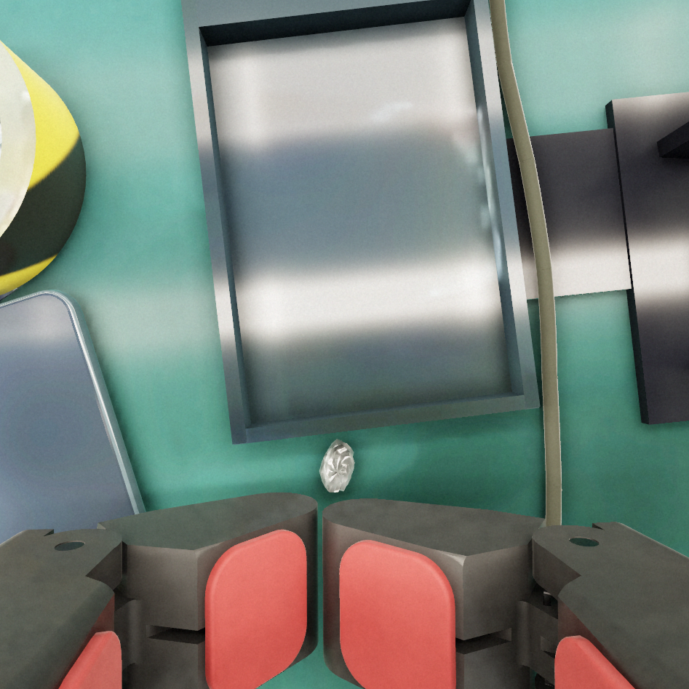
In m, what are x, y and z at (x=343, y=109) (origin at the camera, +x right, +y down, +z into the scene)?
(-0.001, -0.087, 0.193)

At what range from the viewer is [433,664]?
0.372 ft

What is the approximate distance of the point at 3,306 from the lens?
184 millimetres

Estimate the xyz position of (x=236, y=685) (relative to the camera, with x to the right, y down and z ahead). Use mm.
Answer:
(-25, 77, 121)

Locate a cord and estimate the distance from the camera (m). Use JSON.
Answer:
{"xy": [546, 327], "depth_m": 0.190}

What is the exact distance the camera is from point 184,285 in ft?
0.645

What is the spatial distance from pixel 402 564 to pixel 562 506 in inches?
4.17

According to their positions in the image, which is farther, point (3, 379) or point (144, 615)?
point (3, 379)

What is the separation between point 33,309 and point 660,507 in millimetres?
240

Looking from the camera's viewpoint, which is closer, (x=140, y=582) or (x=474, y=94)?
(x=140, y=582)

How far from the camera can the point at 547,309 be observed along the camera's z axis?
18.9 centimetres

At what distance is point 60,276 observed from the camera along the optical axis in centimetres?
19.6

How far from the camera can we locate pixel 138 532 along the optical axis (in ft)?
0.418

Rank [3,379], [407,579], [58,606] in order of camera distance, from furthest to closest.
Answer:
1. [3,379]
2. [407,579]
3. [58,606]

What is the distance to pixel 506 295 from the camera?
0.187 meters

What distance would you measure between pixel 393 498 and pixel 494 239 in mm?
102

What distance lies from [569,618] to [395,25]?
0.195m

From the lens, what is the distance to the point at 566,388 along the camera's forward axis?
0.199m
